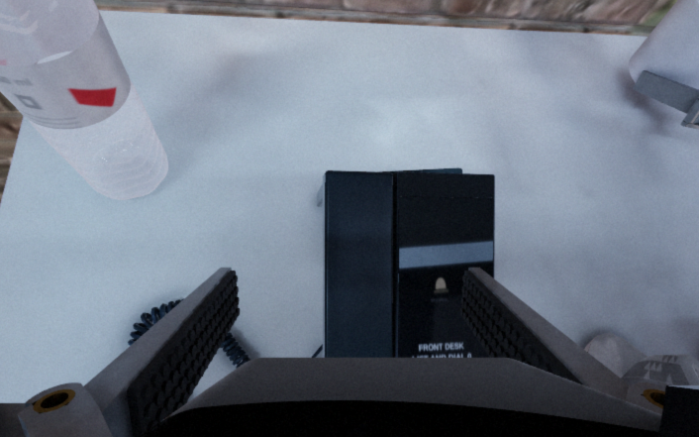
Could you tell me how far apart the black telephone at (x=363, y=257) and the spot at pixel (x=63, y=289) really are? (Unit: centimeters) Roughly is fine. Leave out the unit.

23

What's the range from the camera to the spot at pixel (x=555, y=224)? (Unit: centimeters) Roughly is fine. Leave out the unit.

37

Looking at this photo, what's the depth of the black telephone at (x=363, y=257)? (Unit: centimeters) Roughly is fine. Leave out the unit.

23

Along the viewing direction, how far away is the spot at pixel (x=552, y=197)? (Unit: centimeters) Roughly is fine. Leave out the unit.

39

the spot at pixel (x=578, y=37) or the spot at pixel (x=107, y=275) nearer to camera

spot at pixel (x=107, y=275)

